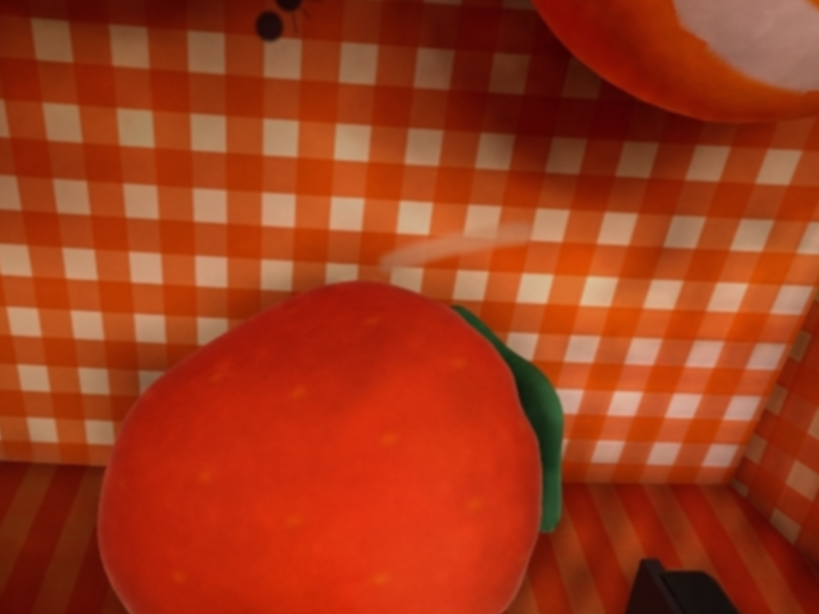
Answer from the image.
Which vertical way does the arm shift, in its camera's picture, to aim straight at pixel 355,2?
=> up
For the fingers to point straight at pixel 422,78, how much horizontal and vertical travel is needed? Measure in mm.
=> right 17 / up 59
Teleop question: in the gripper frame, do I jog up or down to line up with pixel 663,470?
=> down
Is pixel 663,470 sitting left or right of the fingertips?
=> right
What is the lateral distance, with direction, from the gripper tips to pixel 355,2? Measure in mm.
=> right 7
